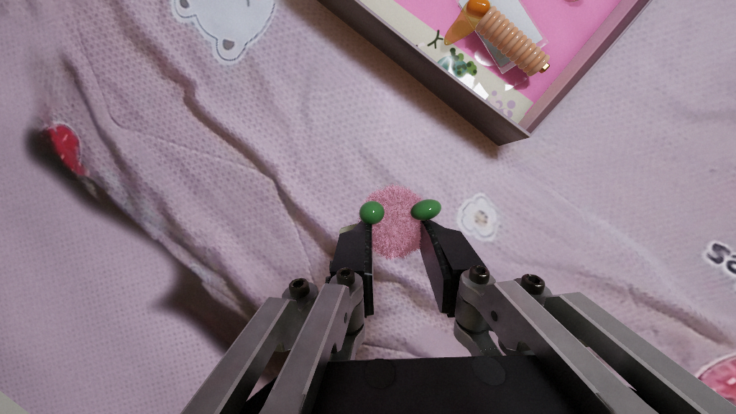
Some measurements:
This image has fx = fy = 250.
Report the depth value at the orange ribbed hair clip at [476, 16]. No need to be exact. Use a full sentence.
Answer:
The camera is separated from the orange ribbed hair clip at [476, 16] by 19 cm.
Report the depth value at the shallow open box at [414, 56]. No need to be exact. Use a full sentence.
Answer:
The camera is separated from the shallow open box at [414, 56] by 18 cm.
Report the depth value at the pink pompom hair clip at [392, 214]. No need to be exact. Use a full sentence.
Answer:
The camera is separated from the pink pompom hair clip at [392, 214] by 12 cm.
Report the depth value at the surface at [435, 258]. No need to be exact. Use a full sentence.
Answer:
The camera is separated from the surface at [435, 258] by 9 cm.
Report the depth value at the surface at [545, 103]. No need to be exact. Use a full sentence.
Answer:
The camera is separated from the surface at [545, 103] by 19 cm.
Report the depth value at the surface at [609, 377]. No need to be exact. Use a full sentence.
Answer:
The camera is separated from the surface at [609, 377] by 4 cm.
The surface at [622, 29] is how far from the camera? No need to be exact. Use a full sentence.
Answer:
From the viewpoint of this photo, the surface at [622, 29] is 17 cm away.
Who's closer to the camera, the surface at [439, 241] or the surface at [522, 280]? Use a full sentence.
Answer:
Between the surface at [439, 241] and the surface at [522, 280], the one that comes first in depth is the surface at [522, 280].
